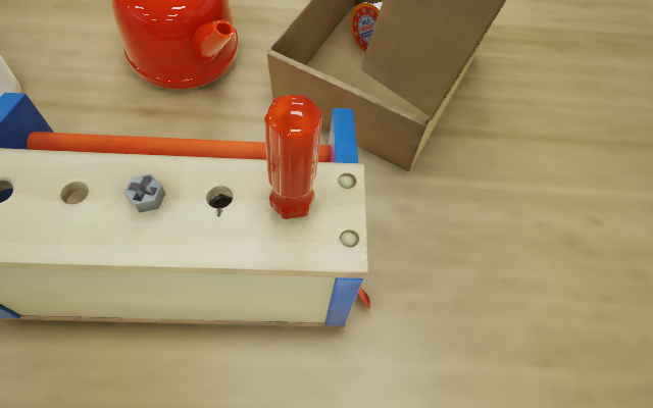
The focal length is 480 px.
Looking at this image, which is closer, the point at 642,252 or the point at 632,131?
the point at 642,252

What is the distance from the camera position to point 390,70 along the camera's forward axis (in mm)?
346

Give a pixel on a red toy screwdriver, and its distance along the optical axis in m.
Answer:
[293, 189], 0.239 m

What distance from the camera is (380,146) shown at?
0.42 meters

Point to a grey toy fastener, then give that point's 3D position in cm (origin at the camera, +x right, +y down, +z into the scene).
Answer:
(147, 195), at (-9.6, -0.5, 25.7)

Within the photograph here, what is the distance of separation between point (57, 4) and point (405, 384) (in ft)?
1.66

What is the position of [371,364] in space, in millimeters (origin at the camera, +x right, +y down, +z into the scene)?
(33, 117, 349)

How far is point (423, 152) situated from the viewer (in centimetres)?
44.3

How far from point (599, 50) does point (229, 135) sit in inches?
16.17

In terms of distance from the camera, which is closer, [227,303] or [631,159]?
[227,303]

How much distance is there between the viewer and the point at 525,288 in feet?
1.26

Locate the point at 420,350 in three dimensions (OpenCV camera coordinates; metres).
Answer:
(0.070, 0.109, 0.356)

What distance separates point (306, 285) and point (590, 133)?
349 millimetres

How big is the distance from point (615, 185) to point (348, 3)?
12.56 inches

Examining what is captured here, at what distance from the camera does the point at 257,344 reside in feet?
1.15

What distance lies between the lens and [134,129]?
17.10 inches

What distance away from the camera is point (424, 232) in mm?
404

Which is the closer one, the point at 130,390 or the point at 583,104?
the point at 130,390

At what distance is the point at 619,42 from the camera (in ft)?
1.74
